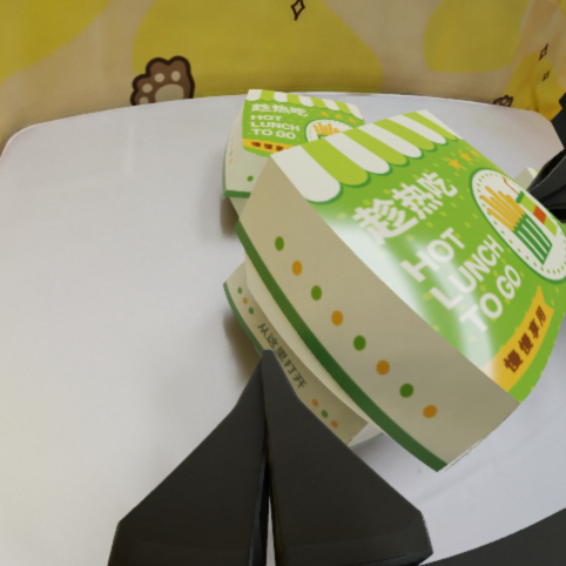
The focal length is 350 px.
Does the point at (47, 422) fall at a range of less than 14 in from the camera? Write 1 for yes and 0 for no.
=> 1
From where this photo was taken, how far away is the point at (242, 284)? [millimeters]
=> 177 mm
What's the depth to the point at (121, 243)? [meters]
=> 0.248 m
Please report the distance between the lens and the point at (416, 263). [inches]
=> 3.4 in
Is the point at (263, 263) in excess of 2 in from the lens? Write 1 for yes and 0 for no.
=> 1
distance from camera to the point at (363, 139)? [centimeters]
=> 11.6 cm
